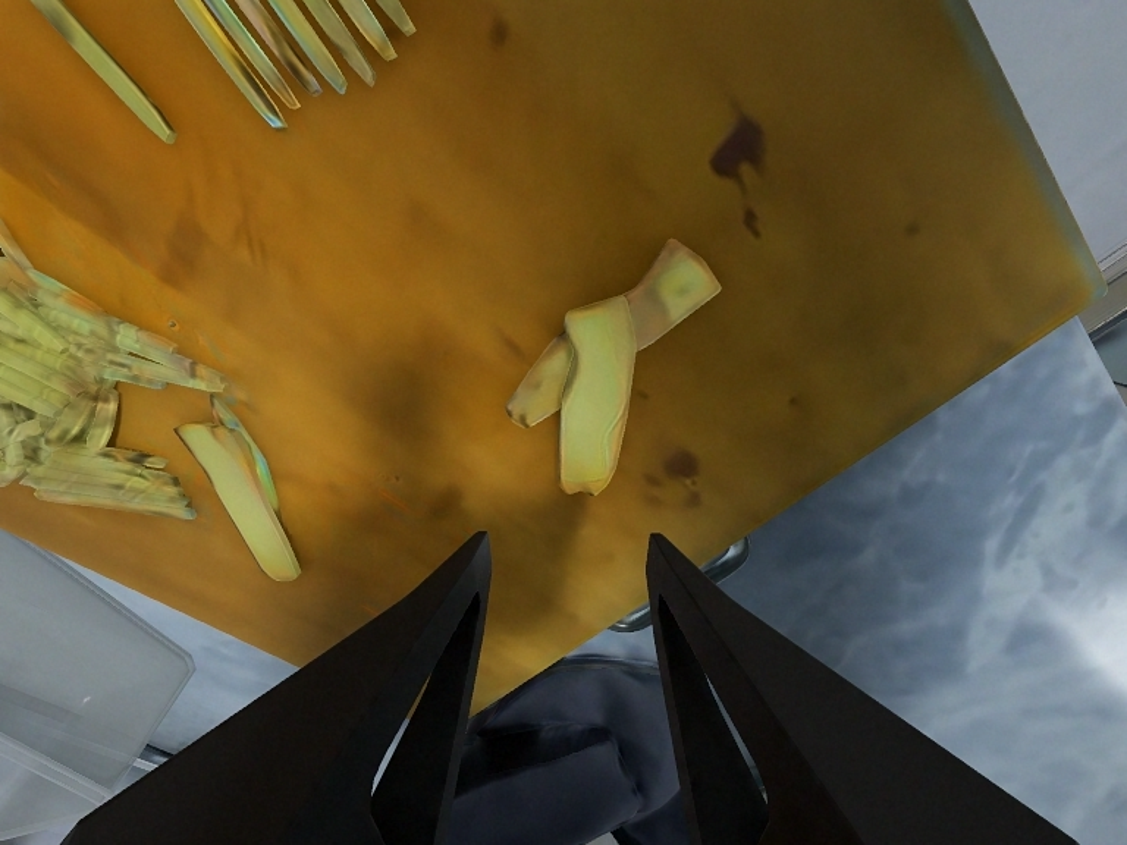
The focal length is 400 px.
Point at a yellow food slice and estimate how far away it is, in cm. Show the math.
Pixel: (605, 370)
Edges: (562, 393), (629, 396)
Span in the image = √((629 - 562)² + (396 - 393)²) = 67 px
Physical span ≈ 2.3 cm
Depth = focal length · physical span / span in the image = 400 · 2.3 / 67 = 13.7 cm
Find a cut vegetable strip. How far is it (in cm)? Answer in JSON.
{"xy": [325, 65], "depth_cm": 9.9}
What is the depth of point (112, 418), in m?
0.146
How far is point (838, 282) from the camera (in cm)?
12.2
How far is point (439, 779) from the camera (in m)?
0.075
